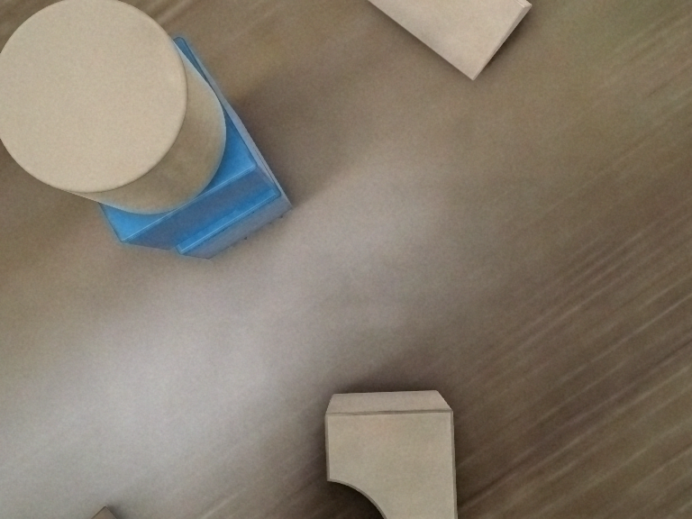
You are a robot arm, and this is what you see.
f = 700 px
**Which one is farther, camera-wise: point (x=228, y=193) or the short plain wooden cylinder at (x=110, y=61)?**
Point (x=228, y=193)

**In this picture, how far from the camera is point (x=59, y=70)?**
Approximately 10.4 cm

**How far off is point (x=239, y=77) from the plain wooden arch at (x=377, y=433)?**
Approximately 10.3 cm

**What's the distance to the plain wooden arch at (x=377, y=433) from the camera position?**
Approximately 16.0 cm

